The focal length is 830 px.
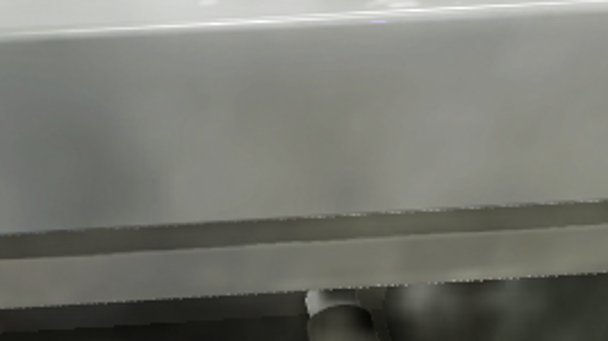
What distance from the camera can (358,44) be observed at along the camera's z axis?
11.5 centimetres

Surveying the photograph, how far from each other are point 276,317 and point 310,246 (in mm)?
319

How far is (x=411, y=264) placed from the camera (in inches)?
6.01

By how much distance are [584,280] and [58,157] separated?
0.20 m

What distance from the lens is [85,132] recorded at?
0.11 m

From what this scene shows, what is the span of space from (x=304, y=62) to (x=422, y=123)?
0.85 inches

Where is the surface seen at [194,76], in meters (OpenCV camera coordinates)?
(-0.015, -0.013, 0.112)

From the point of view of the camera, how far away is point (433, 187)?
0.439 feet

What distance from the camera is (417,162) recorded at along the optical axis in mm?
130

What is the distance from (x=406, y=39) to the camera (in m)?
0.12

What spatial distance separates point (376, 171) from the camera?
0.13 m

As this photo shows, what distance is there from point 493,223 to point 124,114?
0.07 metres

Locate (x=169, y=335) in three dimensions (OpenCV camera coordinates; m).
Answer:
(-0.071, 0.088, 0.437)

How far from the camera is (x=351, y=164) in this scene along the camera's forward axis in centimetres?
12.8

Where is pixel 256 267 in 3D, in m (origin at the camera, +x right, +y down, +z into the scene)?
(-0.008, 0.017, 0.145)

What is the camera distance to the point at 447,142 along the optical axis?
129 mm
